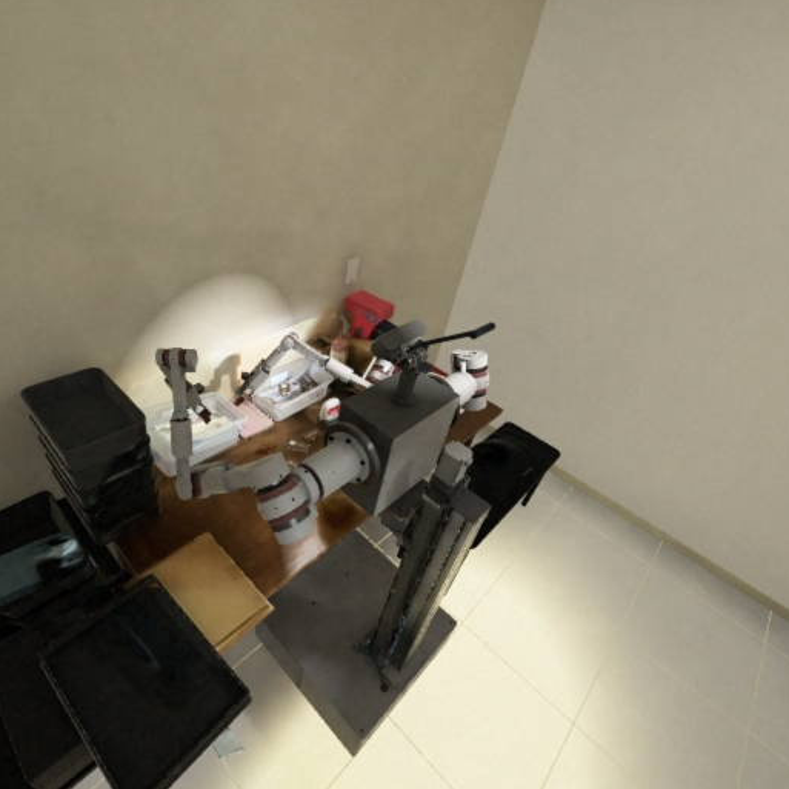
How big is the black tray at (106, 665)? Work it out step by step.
Actual size ≈ 44.8 cm
Edges: (91, 613), (193, 762)
Size in pixels = √((193 − 91)² + (762 − 613)²) = 181 px
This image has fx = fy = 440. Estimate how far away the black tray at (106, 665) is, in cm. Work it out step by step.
Distance = focal length × actual size ÷ size in pixels = 440 × 44.8 ÷ 181 = 108.9 cm
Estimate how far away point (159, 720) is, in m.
1.03
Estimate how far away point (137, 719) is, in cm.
102.3
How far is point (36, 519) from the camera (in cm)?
144.2
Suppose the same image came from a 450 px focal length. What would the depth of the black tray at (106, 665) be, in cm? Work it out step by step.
Distance = focal length × actual size ÷ size in pixels = 450 × 44.8 ÷ 181 = 111.4 cm
